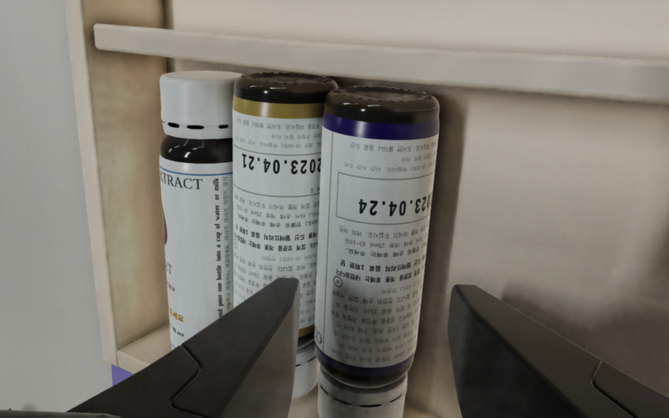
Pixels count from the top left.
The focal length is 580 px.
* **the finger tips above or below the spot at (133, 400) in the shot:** Above.
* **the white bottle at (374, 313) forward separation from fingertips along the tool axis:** 0.8 cm.
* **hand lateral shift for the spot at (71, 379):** 11.9 cm left.
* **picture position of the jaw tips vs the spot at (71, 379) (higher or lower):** Higher.
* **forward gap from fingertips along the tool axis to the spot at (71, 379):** 10.3 cm.
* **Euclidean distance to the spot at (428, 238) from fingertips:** 3.0 cm.
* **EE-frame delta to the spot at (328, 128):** 0.9 cm left; 3.1 cm up; 1.5 cm forward.
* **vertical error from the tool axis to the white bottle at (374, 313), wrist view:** 0.6 cm down.
